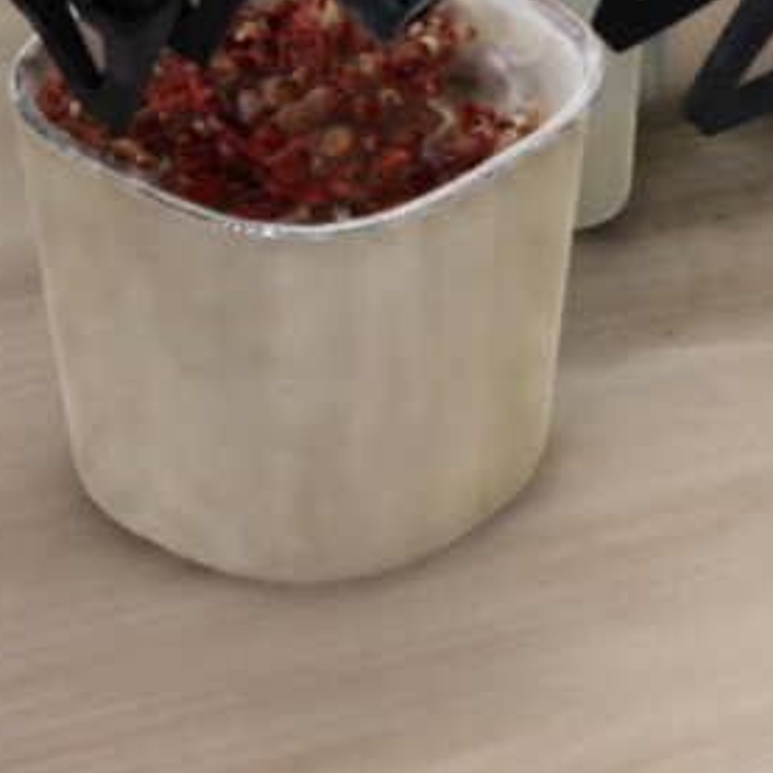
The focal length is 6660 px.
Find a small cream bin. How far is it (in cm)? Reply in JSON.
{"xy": [193, 389], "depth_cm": 182.8}
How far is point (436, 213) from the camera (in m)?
1.798
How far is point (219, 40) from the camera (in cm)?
177.9
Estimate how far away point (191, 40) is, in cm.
178.6
